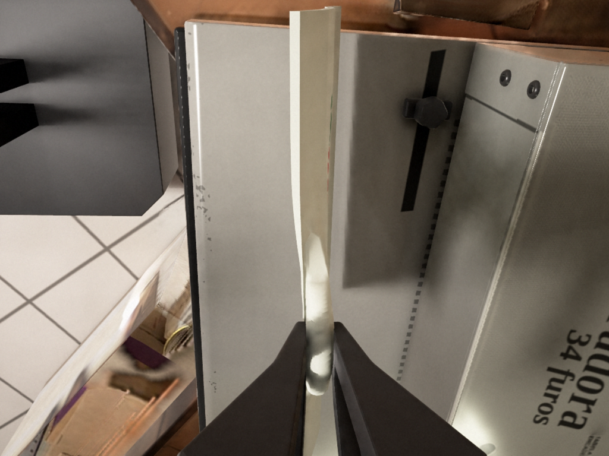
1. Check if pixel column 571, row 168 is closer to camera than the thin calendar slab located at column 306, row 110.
No
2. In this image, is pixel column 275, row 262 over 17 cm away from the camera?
Yes
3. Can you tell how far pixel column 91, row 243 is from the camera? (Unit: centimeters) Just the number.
142.5
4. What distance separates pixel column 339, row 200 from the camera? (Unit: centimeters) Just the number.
30.6
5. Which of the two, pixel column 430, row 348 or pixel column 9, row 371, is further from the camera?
pixel column 9, row 371
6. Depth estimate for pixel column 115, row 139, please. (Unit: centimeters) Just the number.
103.8
